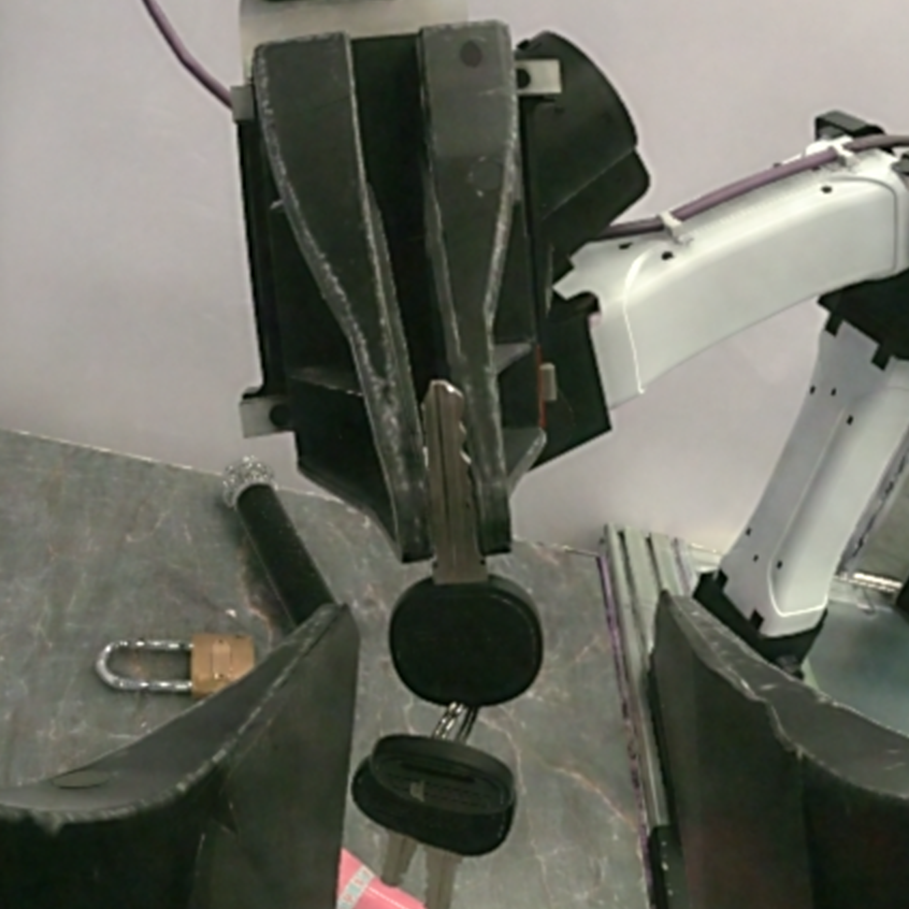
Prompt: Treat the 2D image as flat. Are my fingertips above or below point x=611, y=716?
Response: above

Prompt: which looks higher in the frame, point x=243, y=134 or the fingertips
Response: point x=243, y=134

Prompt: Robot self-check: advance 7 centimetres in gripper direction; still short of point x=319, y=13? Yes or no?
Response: yes

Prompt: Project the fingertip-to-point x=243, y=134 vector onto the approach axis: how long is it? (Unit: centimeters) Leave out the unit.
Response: 11.1

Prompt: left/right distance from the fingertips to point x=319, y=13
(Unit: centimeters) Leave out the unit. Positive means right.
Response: -4.3

